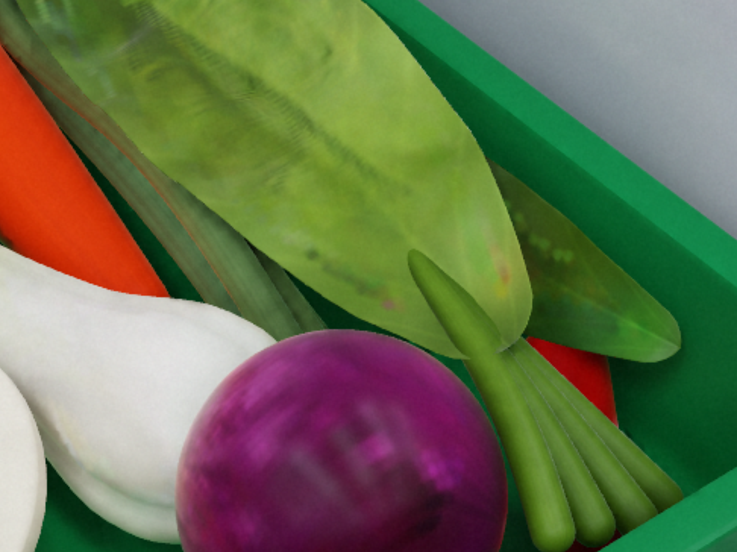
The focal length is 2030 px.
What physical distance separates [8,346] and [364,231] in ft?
0.278

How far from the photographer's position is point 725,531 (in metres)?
0.393

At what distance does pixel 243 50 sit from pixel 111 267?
6.4 centimetres

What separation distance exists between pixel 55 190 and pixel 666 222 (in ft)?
0.517

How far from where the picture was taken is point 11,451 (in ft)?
1.396

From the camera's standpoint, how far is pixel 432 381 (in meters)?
0.397

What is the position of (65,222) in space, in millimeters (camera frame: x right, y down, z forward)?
(-76, -14, 510)

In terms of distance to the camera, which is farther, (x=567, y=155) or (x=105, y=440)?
(x=567, y=155)

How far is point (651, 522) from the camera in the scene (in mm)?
394

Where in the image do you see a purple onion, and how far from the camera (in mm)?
(348, 534), 379 mm

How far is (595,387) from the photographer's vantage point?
0.472 meters

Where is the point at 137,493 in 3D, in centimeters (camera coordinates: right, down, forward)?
(-5.0, 4.7, 43.7)

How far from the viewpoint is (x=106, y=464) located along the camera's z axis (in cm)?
43.7

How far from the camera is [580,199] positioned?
48.0 centimetres

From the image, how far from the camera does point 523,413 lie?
410 mm

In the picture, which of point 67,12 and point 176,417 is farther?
point 67,12

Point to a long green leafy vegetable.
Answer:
(449,229)

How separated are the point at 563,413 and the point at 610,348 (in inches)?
2.29

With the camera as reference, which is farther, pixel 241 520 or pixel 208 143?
pixel 208 143
